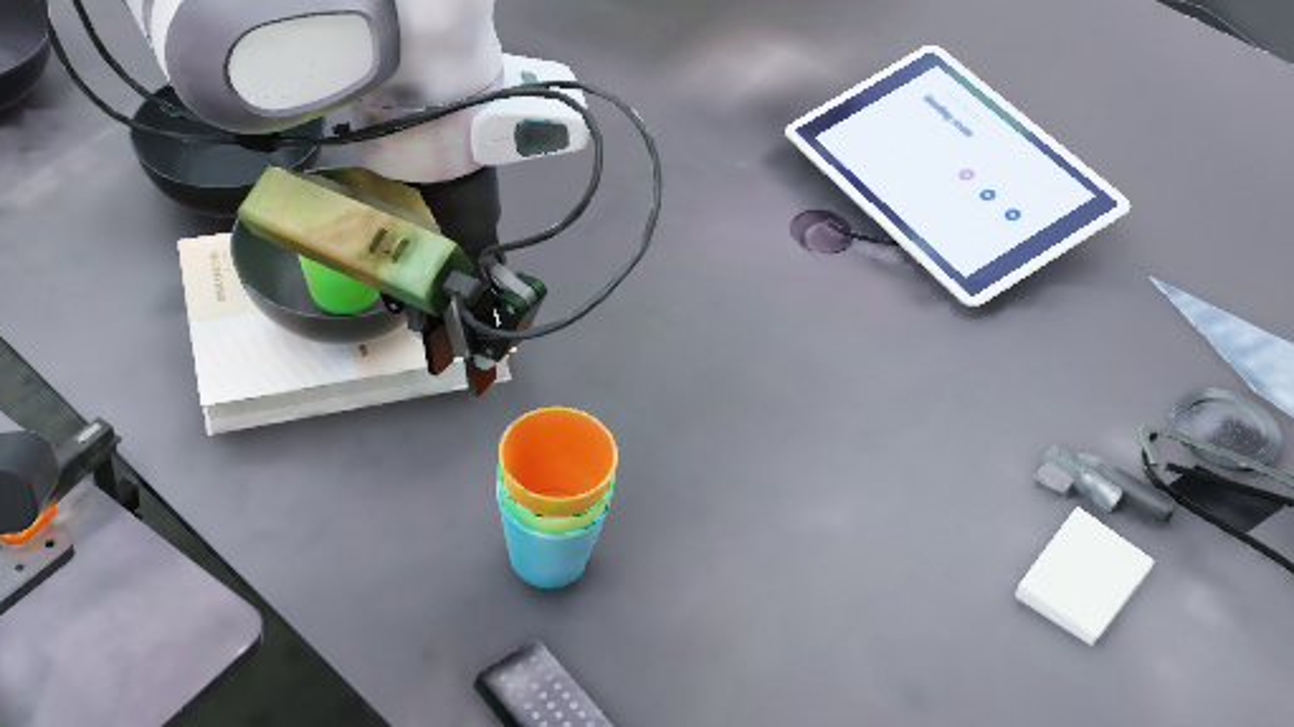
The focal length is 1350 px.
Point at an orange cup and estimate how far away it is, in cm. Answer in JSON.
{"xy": [558, 454], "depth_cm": 95.0}
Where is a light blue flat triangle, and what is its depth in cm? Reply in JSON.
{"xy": [1259, 353], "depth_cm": 116.2}
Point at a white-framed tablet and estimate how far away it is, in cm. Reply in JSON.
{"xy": [1001, 226], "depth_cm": 120.7}
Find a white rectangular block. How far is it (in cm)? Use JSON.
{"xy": [1080, 596], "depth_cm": 97.8}
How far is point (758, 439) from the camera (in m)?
1.075
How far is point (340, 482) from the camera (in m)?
1.028
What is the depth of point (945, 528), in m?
1.026
